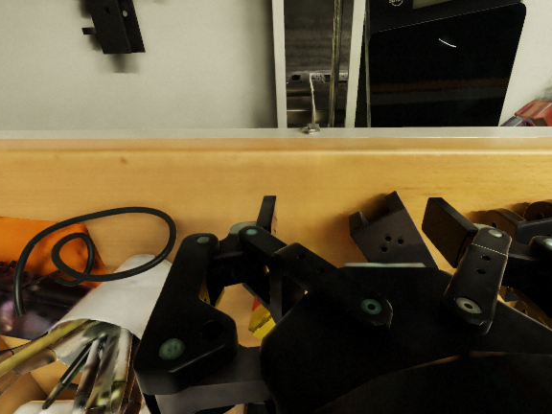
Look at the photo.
[request] The pen at (60, 349) — depth in centimetres? Just the number.
[reply] 20
[request] Say whether the black bracket at (109, 19) is located less than 16 centimeters from the camera that shot this.
[reply] No
[request] How far is the coiled black cable at (126, 210) from me, looking through this camera in centimetres? Just the number.
[reply] 26
[request] Depth check: which is nearer the camera, point (419, 209) or point (302, 54)?
[reply] point (419, 209)
[request] What is the distance between the camera and point (18, 386) in centimetres? Just the number.
[reply] 40
[request] Which is more close to camera, point (90, 161) or point (304, 49)?
[reply] point (90, 161)
